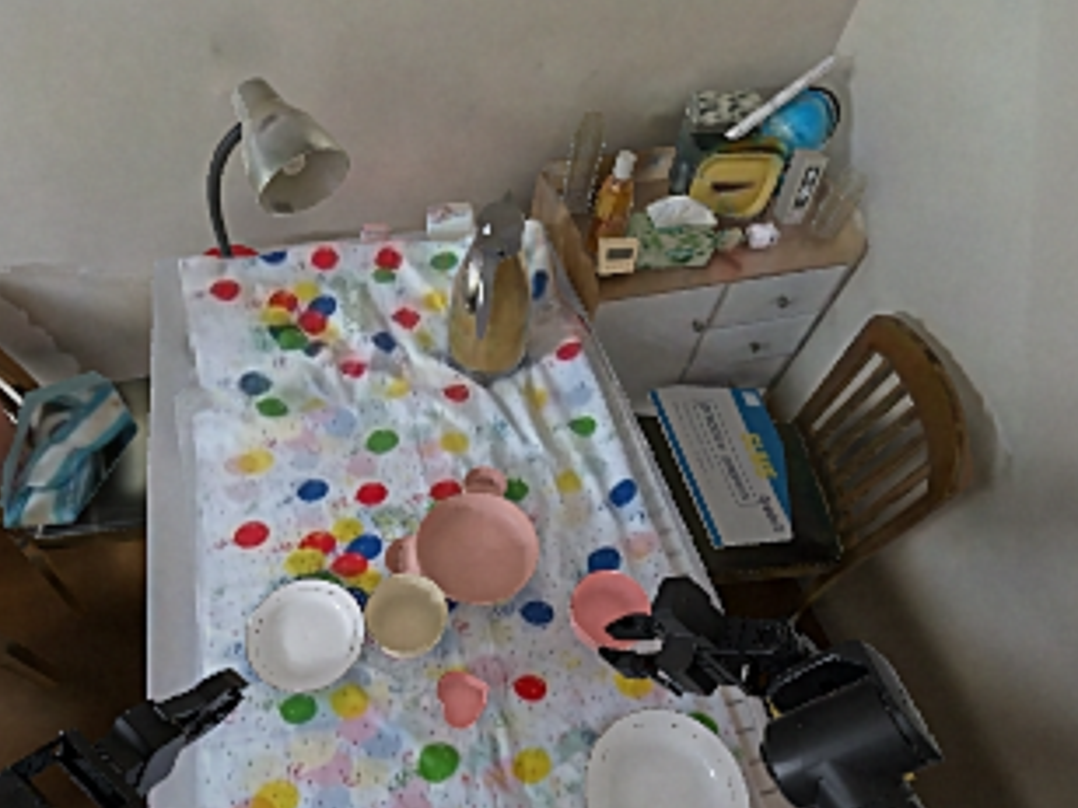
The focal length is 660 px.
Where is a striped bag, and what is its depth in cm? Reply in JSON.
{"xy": [92, 417], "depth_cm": 128.0}
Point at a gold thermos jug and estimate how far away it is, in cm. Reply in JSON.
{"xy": [481, 330], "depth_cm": 97.8}
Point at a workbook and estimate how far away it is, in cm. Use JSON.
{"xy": [743, 494], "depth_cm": 142.4}
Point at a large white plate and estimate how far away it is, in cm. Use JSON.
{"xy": [677, 771], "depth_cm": 82.5}
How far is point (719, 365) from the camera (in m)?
1.549
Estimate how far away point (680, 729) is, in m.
0.833
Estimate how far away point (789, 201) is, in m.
1.337
